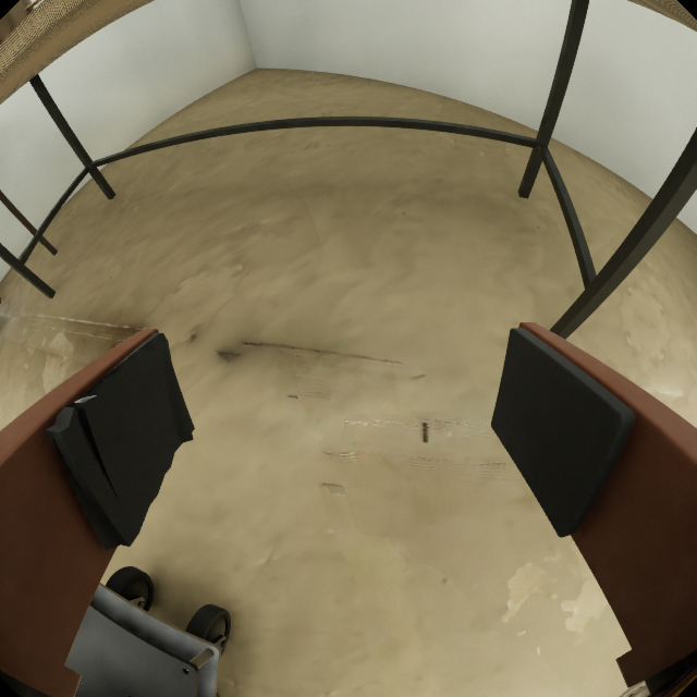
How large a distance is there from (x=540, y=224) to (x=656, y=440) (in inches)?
53.07

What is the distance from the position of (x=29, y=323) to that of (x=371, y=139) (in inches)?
77.13

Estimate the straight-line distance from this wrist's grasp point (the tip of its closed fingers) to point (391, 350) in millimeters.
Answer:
849

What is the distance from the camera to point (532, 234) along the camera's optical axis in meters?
1.05

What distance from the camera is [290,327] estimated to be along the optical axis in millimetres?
965

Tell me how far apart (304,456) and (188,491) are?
35.3cm

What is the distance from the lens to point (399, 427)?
0.82m

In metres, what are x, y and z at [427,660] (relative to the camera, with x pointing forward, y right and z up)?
(0.551, 0.199, -0.788)

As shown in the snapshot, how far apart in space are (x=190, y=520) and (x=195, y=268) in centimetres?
85.4

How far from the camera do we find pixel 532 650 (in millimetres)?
516

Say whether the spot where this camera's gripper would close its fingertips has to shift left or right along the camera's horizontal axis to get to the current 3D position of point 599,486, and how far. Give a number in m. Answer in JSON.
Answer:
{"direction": "right", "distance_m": 0.039}

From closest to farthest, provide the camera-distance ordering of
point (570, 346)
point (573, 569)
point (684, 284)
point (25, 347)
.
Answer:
point (570, 346) < point (573, 569) < point (684, 284) < point (25, 347)

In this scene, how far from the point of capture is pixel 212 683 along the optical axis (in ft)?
1.14

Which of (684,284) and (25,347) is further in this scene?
(25,347)

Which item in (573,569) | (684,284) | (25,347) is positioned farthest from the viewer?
(25,347)

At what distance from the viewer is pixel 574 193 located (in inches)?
44.99

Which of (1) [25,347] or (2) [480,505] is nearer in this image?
(2) [480,505]

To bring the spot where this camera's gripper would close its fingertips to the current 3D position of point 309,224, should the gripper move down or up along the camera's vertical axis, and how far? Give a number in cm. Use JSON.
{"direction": "up", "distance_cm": 45.5}

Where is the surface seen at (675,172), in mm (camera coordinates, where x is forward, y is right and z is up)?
(294, 543, 292)

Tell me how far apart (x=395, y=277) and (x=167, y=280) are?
2.746ft

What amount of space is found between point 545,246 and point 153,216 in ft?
5.52

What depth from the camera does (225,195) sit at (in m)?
1.27

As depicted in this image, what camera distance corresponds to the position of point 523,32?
0.93m

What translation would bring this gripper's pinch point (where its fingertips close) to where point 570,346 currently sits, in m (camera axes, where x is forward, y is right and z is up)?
(-0.017, 0.043, 0.008)

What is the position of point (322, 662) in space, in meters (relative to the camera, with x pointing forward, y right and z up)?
(0.569, -0.065, -0.801)

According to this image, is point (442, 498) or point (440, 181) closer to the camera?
point (442, 498)

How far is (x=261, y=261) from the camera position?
42.57 inches
